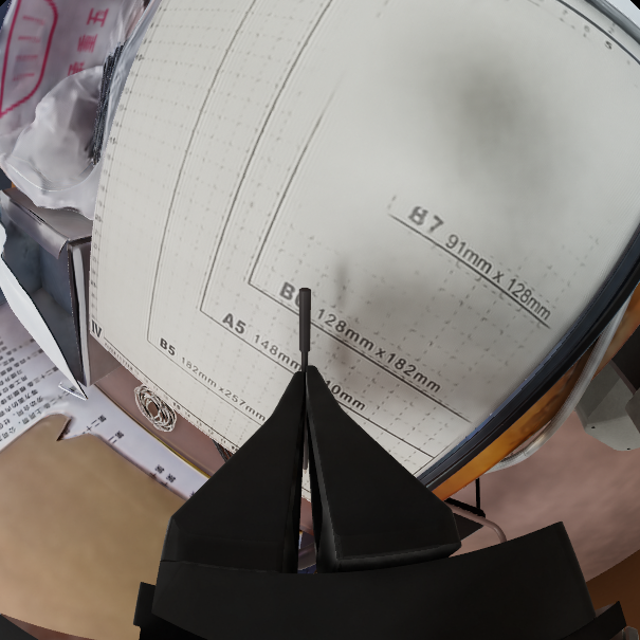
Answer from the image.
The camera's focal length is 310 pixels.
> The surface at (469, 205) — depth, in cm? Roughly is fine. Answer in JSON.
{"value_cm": 9}
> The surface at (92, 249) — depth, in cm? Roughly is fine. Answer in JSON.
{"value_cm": 17}
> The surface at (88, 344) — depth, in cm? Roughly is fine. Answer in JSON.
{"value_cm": 22}
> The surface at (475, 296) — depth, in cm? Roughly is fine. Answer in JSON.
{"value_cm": 10}
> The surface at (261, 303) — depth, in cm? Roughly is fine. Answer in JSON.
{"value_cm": 14}
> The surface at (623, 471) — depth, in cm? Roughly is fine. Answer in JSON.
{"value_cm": 82}
